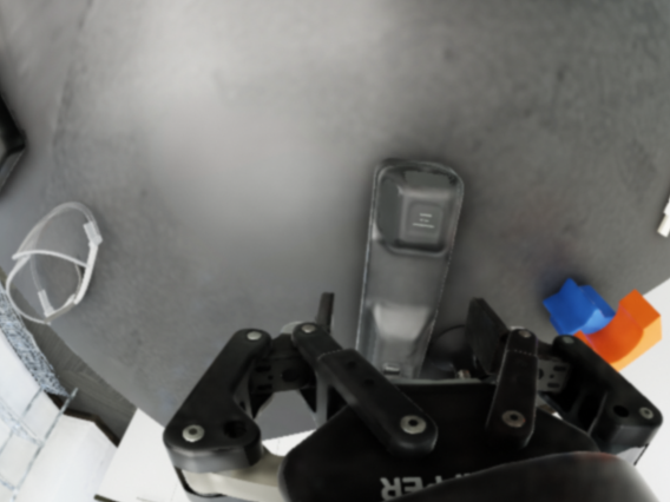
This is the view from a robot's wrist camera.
distance from camera to the blue block at pixel (566, 316)?
7.3 inches
What is the distance between the camera and the clear safety glasses at pixel (54, 232)?
6.8 inches
How far does the spot at pixel (50, 92) lie from the point of view of this shot?
6.2 inches
is the spot at pixel (204, 410) closer than 1 inch to the camera
True or false?
false
How far does the camera sit from the spot at pixel (157, 388)?
11.6 inches
